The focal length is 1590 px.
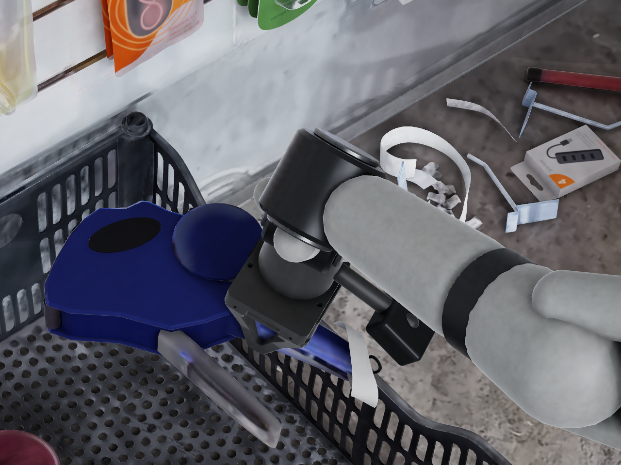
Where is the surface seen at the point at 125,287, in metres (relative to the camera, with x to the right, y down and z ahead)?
(-0.139, 0.042, 1.190)

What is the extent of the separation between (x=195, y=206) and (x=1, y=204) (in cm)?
17.1

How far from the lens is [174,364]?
3.897 ft

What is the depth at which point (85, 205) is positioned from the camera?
141.4 cm

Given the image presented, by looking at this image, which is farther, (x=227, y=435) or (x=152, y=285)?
(x=227, y=435)

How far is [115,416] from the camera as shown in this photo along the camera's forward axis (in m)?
1.414

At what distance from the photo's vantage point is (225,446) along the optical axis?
140.3 cm

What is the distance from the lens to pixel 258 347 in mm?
1199

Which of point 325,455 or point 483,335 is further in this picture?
point 325,455

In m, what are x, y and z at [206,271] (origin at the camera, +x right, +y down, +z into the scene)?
(-0.079, 0.030, 1.202)

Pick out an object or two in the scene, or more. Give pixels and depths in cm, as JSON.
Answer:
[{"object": "white label scraps", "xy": [449, 203], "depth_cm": 160.8}, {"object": "black plastic crate", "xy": [131, 143], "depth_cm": 139.3}, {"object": "white box", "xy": [587, 158], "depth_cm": 164.2}, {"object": "metal hook", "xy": [526, 215], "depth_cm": 159.1}, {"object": "blue price label gun", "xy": [154, 275], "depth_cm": 119.9}, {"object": "label backing scrap", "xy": [394, 138], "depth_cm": 164.5}]

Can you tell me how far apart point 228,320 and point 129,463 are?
0.249 metres

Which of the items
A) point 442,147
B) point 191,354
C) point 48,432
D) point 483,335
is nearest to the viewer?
point 483,335

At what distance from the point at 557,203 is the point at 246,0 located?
0.398 meters

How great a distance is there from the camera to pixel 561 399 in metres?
0.802

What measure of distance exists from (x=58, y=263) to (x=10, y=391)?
0.876ft

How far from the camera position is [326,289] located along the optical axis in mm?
1128

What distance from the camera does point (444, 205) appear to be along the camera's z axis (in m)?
1.605
